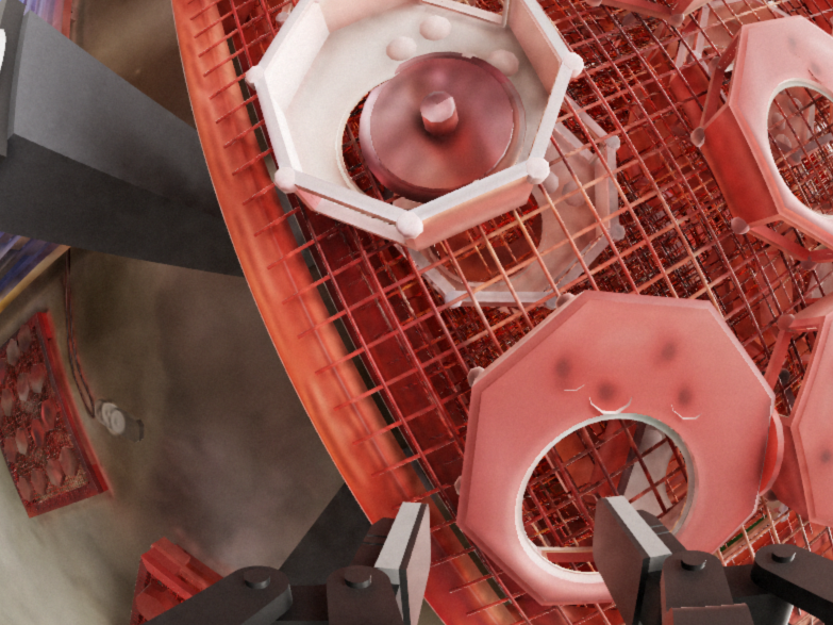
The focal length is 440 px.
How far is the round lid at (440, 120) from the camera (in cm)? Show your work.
Real size ≈ 7.0 cm
Endpoints: (362, 154), (515, 89)
Size in the image = √((515 - 362)² + (154 - 89)²) = 166 px
Distance from the camera = focal length · real size / size in the image = 440 · 7.0 / 166 = 18.6 cm
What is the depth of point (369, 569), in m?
0.068
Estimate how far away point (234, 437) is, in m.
0.925
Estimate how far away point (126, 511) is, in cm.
88.2
